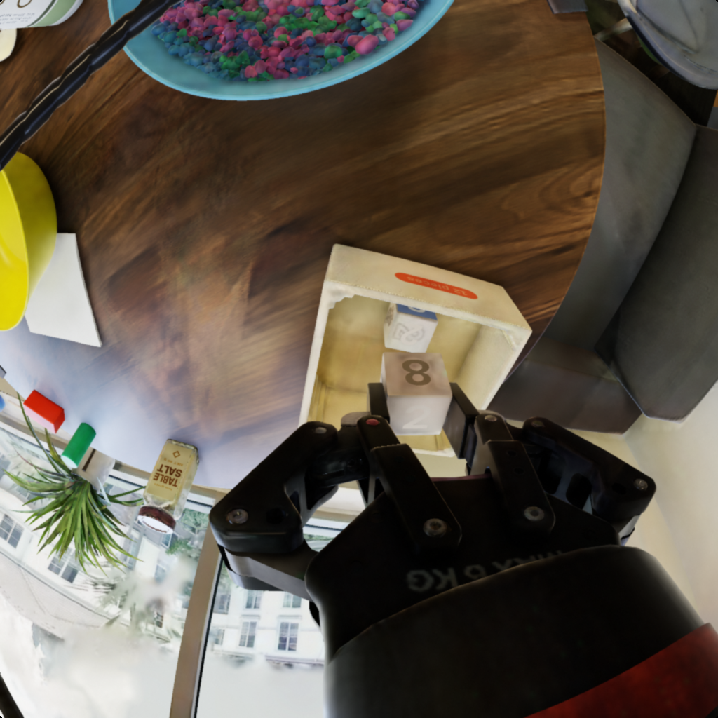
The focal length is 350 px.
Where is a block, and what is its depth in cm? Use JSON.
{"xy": [417, 390], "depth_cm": 15.0}
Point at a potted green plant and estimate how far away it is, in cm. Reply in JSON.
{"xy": [82, 484], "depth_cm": 62.3}
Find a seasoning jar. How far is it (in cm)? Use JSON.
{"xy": [170, 482], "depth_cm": 33.0}
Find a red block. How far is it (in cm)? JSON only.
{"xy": [38, 402], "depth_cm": 33.3}
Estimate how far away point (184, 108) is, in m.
0.167
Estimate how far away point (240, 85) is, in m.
0.126
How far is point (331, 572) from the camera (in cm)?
6.4
